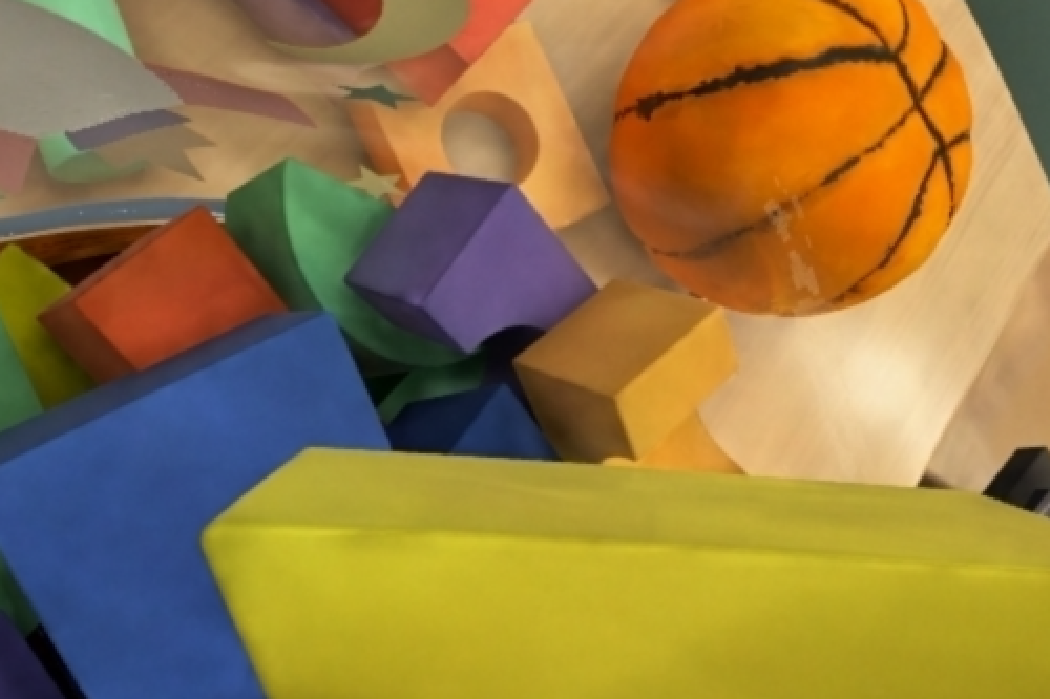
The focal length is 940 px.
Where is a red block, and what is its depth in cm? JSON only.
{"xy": [133, 328], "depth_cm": 21.0}
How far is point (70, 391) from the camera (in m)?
0.245
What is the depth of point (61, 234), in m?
0.265
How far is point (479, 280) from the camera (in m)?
0.216
